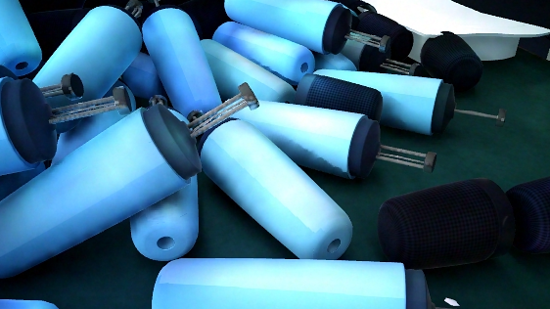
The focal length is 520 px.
camera depth of the black mesh cap at column 453, row 212: 20.8 cm.
camera depth of the spot at pixel column 385, row 308: 16.1 cm.
camera depth of the light blue cylinder at column 327, row 134: 27.3 cm.
camera depth of the spot at pixel column 457, row 258: 21.1 cm.
camera depth of the spot at pixel column 13, row 231: 19.7 cm.
camera depth of the spot at pixel column 180, row 281: 17.8 cm.
